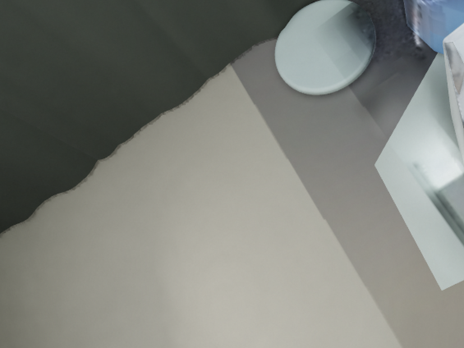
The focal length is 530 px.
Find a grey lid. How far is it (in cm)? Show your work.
Location: (310, 43)
Endpoints: (287, 84), (363, 9)
Size in the image = √((363 - 287)² + (84 - 9)²) = 107 px
Physical size ≈ 29.8 cm
Depth = focal length · physical size / size in the image = 530 · 29.8 / 107 = 147.6 cm
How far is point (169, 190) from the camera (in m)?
1.643
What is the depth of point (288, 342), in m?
1.385
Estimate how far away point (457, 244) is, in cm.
128.2
